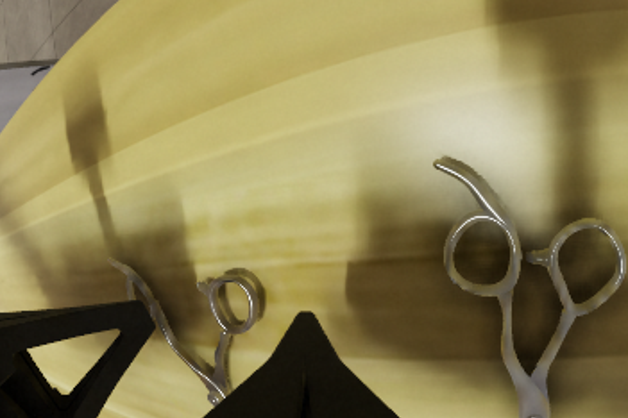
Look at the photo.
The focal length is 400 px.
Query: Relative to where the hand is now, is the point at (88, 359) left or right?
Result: Left
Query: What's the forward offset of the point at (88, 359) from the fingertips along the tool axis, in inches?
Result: About 4.2 inches
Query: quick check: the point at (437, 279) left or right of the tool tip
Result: Right
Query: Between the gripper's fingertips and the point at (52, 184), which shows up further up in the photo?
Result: The point at (52, 184)
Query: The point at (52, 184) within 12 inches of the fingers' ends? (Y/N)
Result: Y
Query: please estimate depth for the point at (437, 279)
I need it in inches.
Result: About 4.9 inches
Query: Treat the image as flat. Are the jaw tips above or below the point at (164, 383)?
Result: Above
